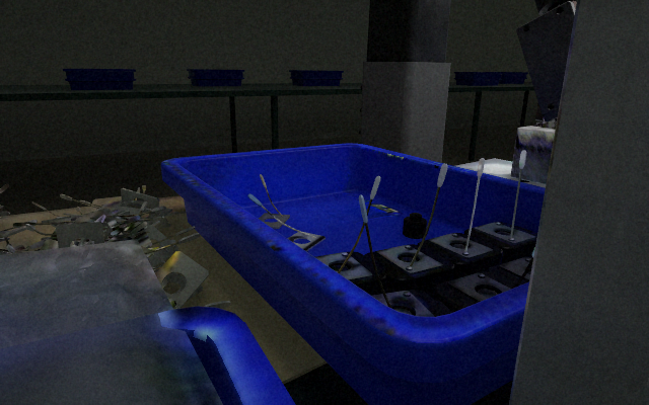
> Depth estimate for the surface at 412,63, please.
about 846 millimeters
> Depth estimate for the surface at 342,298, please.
about 181 millimeters
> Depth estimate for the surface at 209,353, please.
about 163 millimeters
